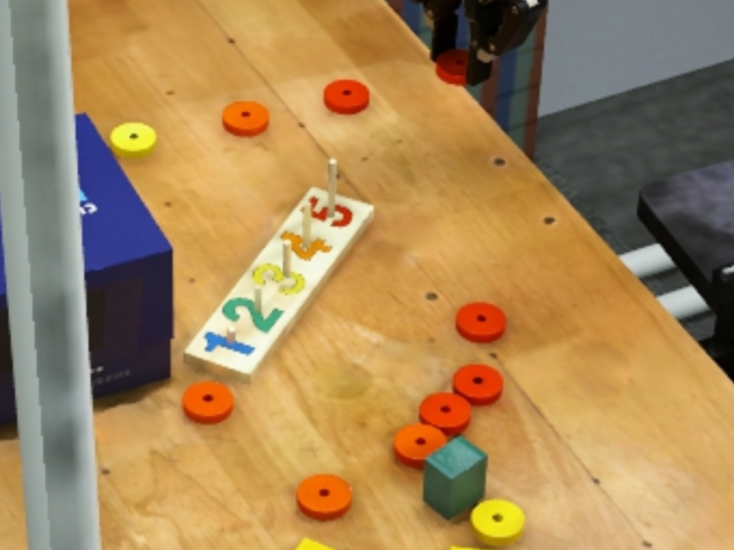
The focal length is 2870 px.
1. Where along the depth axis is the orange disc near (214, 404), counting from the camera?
2.02 m.
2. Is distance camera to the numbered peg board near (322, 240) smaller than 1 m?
No.
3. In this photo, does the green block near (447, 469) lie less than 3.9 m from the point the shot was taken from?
Yes.
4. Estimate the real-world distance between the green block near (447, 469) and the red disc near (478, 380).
0.14 m.
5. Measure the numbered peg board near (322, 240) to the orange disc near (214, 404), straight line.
0.20 m.
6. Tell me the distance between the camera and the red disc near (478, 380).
2.06 m.
